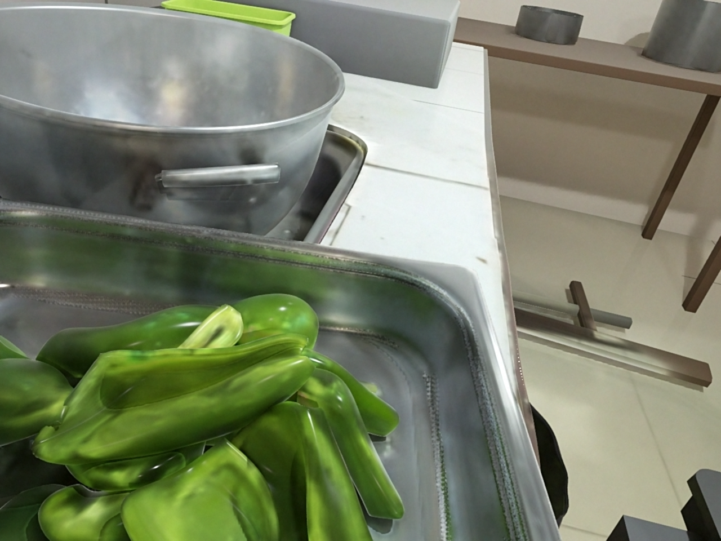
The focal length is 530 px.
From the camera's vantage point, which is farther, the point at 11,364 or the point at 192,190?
the point at 192,190

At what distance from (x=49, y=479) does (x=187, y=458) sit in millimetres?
67

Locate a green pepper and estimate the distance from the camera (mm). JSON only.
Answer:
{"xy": [146, 391], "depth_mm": 255}

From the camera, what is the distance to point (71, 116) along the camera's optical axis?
362 millimetres

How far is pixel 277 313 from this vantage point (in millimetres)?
288

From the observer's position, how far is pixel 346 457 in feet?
0.785

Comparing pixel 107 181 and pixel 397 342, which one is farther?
pixel 107 181

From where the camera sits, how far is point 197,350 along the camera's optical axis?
0.234 m

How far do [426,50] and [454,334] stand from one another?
79.9cm

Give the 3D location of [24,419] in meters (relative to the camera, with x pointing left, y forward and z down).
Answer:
(0.137, 0.217, 0.061)

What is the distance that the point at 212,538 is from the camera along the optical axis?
0.193 m

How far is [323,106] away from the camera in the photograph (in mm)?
475

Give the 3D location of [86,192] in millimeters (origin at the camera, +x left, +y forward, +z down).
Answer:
(216, 418, -62)

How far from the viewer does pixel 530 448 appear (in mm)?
223

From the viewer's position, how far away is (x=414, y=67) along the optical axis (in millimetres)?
993

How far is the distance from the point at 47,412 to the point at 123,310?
0.130 m

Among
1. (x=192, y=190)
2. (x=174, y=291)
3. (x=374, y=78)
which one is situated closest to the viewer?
(x=174, y=291)
